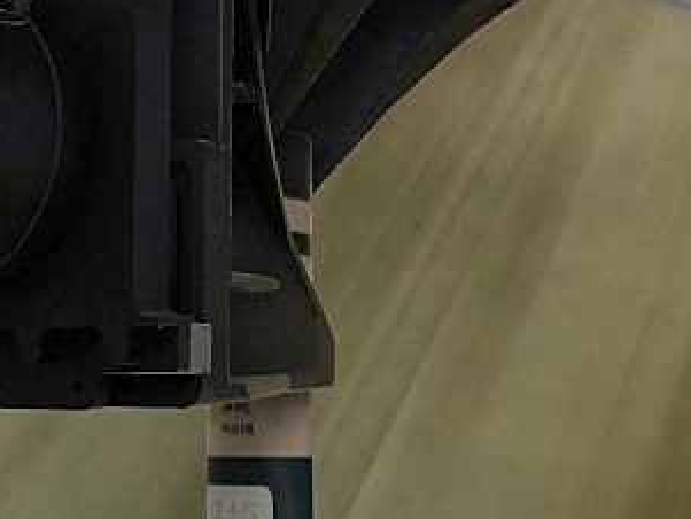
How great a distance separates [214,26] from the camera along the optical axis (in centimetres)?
29.2

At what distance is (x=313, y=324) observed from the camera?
35.5 cm

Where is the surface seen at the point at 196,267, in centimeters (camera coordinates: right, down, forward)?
(-2.8, 0.1, 28.4)

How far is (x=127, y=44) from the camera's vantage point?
273 mm

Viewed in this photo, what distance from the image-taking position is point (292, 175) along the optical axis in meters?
0.37

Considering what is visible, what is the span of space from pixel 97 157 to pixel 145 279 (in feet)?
0.08

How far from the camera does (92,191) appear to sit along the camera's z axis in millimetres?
276

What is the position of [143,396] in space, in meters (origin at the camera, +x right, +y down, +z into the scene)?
(-0.038, 0.026, 0.289)

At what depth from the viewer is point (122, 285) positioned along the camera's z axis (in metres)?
0.27

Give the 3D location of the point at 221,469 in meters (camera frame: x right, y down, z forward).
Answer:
(-0.029, 0.050, 0.364)

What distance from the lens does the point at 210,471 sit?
1.209 ft

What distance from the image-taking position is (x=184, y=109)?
0.967 feet

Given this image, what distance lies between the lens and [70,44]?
27.7 cm
